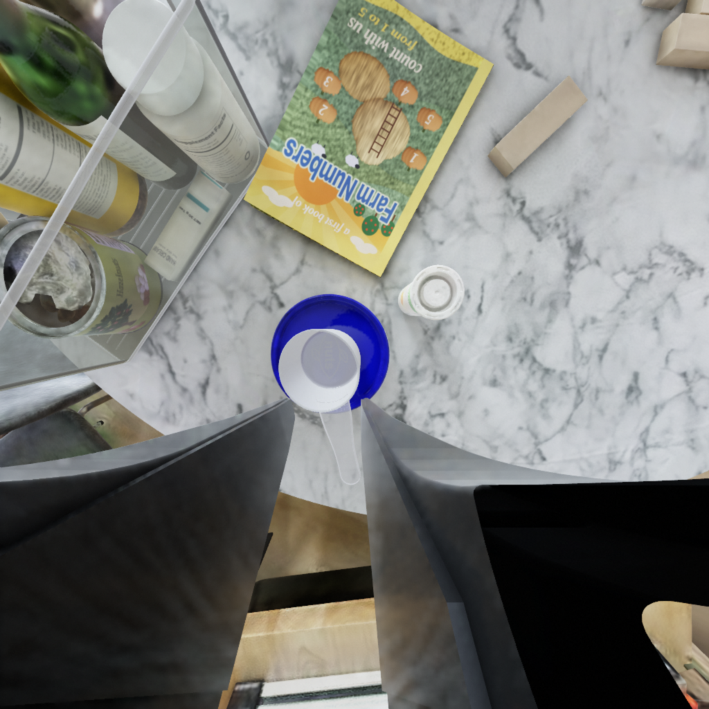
Query: How much is the distance from the clear case at pixel (185, 126) to the wooden block at pixel (543, 113)? (Unit: cm)
Result: 26.5 cm
Query: I need to know which is nearer the camera, the yellow book at pixel (424, 88) or pixel (61, 557).
Result: Pixel (61, 557)
Query: Depth of the measuring scoop at pixel (317, 354) from the viewer? (Unit: cm)
Result: 20.7 cm
Query: The clear case at pixel (185, 126) — depth? (Unit: cm)
Result: 16.6 cm
Query: Tell me which of the wooden block at pixel (543, 113) and pixel (88, 115) sits nearer to the lens.
Result: Pixel (88, 115)
